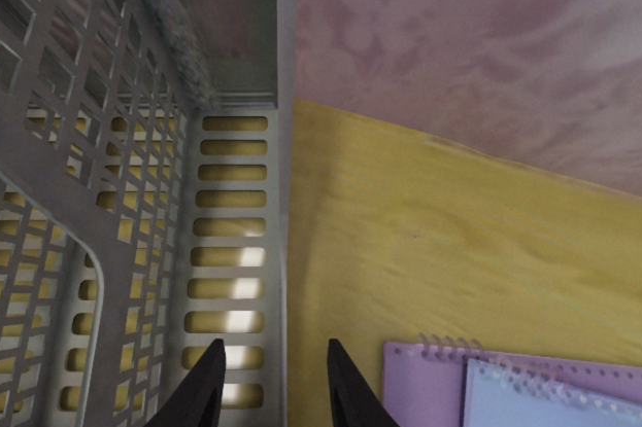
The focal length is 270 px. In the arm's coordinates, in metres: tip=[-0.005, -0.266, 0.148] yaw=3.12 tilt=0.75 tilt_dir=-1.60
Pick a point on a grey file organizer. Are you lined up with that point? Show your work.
Grey file organizer: pixel (164, 72)
Where the gripper would land if lowered straight down: (279, 323)
Error right in the image ≈ -0.077 m
Error up in the image ≈ 0.164 m
Image right, in the arm's axes = (cos(yaw), sin(yaw)) = (cos(3.12), sin(3.12)) = (-1.000, 0.022)
Image up, in the arm's axes = (-sin(yaw), cos(yaw)) = (-0.022, -1.000)
Move = error right * image right + error up * image up = -0.077 * (-1.000, 0.022) + 0.164 * (-0.022, -1.000) = (0.073, -0.166) m
New position = tip + move = (-0.005, -0.266) + (0.073, -0.166) = (0.068, -0.432) m
Length of the move = sqrt(0.073^2 + (-0.166)^2) = 0.181 m
Lined up (within 0.02 m)? 0.181 >= 0.02, so no
